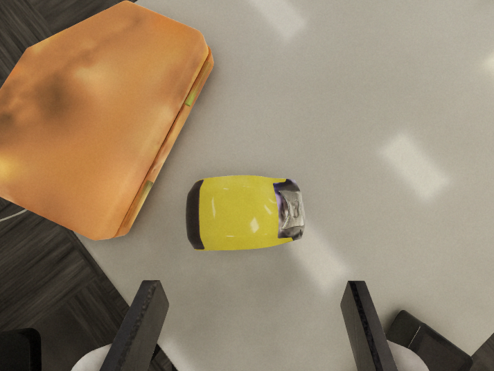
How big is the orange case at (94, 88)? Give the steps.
Actual size ≈ 18.4 cm
Opposite edges: (32, 212), (138, 4)
Size in the image = sqrt((138 - 32)^2 + (212 - 4)^2) = 233 px
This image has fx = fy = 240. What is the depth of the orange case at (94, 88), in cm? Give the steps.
Distance = focal length * actual size / size in the image = 240 * 18.4 / 233 = 19.0 cm
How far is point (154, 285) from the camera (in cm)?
10.5
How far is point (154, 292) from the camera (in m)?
0.103
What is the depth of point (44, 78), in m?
0.190
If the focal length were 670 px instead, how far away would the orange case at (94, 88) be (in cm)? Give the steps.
Distance = focal length * actual size / size in the image = 670 * 18.4 / 233 = 52.9 cm
